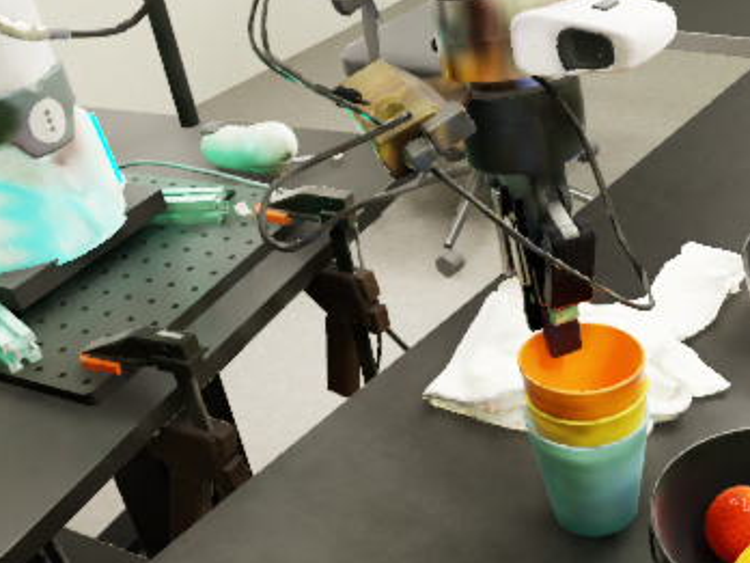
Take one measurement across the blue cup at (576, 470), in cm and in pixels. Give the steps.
Physical size ≈ 6.3 cm
Endpoints: (541, 472), (641, 468)
Apparent size = √((641 - 541)² + (472 - 468)²) = 100 px
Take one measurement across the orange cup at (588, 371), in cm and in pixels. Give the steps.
Physical size ≈ 7.4 cm
Endpoints: (519, 371), (644, 371)
Apparent size = 644 - 519 = 125 px
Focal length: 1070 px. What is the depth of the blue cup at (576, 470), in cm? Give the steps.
Depth = focal length · physical size / apparent size = 1070 · 6.3 / 100 = 67.4 cm
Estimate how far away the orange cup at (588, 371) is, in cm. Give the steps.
Depth = focal length · physical size / apparent size = 1070 · 7.4 / 125 = 63.3 cm
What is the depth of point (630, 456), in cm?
65.8
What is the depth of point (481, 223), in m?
2.611
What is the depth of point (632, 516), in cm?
70.2
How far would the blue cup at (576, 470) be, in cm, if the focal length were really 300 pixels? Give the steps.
Depth = focal length · physical size / apparent size = 300 · 6.3 / 100 = 18.9 cm
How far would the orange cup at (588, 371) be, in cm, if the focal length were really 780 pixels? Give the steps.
Depth = focal length · physical size / apparent size = 780 · 7.4 / 125 = 46.2 cm
